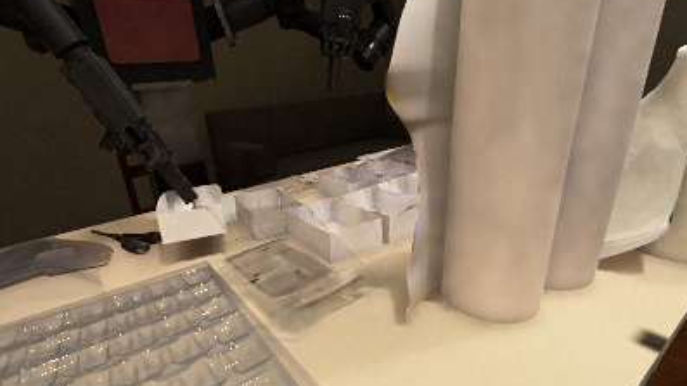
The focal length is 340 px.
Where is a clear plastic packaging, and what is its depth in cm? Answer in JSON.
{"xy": [336, 263], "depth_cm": 35.9}
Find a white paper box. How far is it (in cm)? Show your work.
Location: (205, 222)
Endpoints: (157, 219), (222, 207)
Size in the image = sqrt((222 - 157)^2 + (219 - 207)^2) = 66 px
Physical size: about 8.3 cm
Depth = focal length * physical size / size in the image = 340 * 8.3 / 66 = 42.8 cm
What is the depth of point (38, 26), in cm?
41.6
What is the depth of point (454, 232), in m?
0.302
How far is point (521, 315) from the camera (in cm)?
29.5
